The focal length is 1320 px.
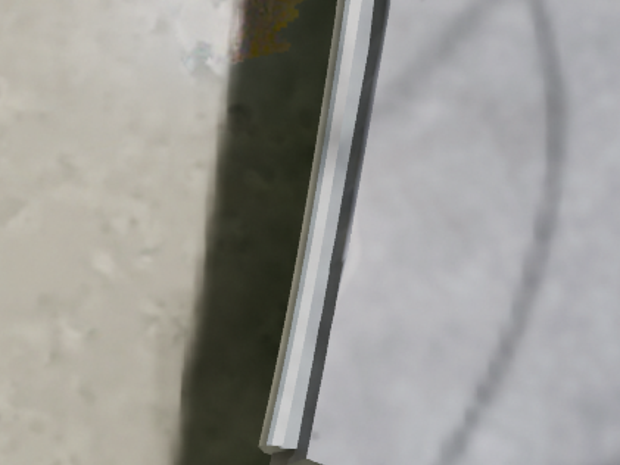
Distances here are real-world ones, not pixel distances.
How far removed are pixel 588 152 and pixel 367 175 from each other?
0.273 feet

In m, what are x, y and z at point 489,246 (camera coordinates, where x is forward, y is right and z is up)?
(0.486, 0.063, -0.005)

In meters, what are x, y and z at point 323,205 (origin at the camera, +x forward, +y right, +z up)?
(0.476, 0.004, 0.010)

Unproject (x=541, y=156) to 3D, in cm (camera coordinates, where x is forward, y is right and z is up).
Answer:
(49.6, 8.2, 2.7)

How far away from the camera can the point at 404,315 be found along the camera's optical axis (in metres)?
0.47

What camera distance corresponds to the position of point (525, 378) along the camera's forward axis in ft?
1.57

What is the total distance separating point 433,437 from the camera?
46.8 cm

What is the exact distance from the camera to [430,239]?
1.577 feet

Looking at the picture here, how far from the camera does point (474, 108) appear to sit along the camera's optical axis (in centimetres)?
49.2

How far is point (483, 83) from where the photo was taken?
1.620 feet

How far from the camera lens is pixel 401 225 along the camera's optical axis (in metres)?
0.48

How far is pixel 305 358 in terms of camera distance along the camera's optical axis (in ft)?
1.58

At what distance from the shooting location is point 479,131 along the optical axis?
0.49 m
